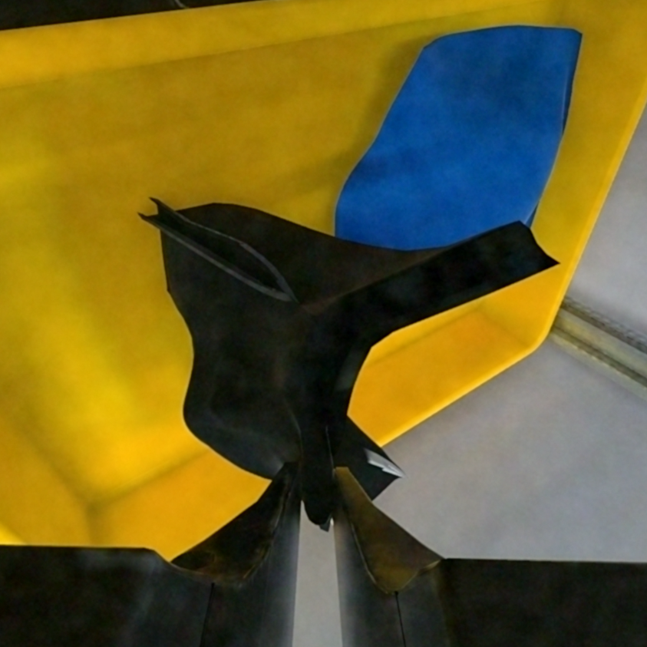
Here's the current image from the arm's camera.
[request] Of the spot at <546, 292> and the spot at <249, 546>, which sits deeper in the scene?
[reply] spot at <546, 292>
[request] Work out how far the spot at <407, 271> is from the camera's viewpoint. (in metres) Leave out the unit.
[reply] 0.119
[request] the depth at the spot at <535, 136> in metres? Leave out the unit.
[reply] 0.241
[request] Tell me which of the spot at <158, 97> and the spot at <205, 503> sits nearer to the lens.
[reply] spot at <158, 97>
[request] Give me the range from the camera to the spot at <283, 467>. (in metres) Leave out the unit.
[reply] 0.130
